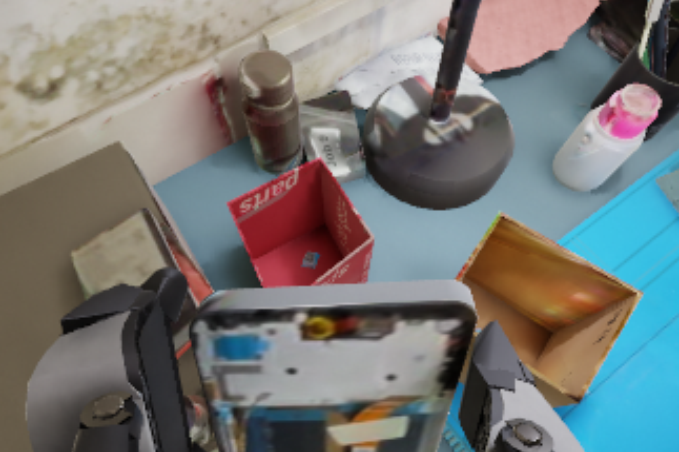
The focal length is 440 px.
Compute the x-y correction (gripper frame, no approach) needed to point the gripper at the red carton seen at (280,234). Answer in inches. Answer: Left by 1.7 in, then down by 3.6 in
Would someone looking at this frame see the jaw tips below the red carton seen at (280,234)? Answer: Yes
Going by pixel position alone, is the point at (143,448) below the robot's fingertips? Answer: Yes
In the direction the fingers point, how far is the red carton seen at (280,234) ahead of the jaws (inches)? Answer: 12.1 in
